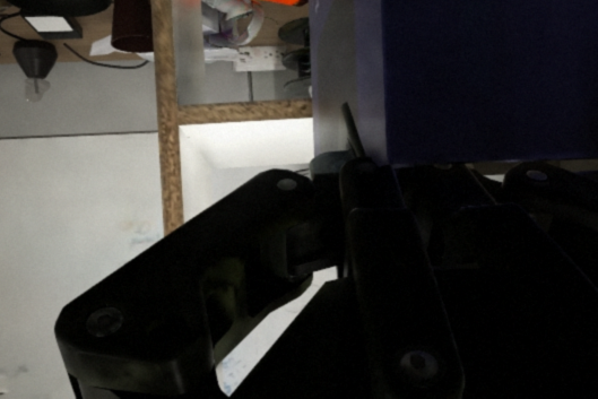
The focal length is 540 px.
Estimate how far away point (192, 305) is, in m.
0.08
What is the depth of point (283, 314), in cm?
144.6
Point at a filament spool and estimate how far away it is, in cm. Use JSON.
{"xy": [289, 35], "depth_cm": 130.8}
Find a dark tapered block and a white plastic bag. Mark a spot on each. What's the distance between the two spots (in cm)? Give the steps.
Dark tapered block: at (35, 53), depth ~ 123.2 cm
White plastic bag: at (215, 52), depth ~ 114.0 cm
Difference across the image ~ 42.0 cm
Depth difference = 123.2 - 114.0 = 9.2 cm
Distance = sqrt(difference across the image**2 + depth difference**2) = sqrt(42.0**2 + 9.2**2) = 43.0 cm
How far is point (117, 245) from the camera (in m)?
1.41
